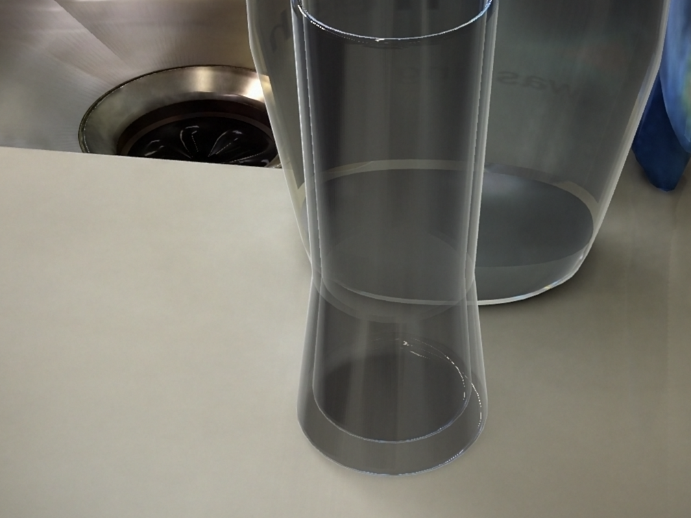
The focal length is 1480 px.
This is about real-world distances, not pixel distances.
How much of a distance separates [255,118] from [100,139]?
0.283ft

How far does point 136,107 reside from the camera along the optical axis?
30.50 inches

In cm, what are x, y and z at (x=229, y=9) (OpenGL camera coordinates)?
(-6.6, 14.2, -84.1)

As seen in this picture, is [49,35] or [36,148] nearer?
[36,148]

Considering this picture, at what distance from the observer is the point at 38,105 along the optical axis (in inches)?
30.11

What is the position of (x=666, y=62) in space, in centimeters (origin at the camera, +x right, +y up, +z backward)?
(7.8, 4.8, -36.0)

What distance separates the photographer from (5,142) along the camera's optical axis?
73.7 cm

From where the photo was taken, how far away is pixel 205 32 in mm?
822

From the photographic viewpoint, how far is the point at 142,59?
800 mm

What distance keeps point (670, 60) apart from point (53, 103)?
1.548 feet

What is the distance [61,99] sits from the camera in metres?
0.770

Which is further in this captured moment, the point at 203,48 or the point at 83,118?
the point at 203,48

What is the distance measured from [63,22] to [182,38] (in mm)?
71

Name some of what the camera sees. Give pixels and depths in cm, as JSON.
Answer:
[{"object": "tumbler", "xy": [427, 127], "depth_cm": 26.8}]

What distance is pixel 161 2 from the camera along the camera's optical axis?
84.9 cm

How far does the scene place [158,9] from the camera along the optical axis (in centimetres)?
84.2

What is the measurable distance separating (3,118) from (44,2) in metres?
0.124
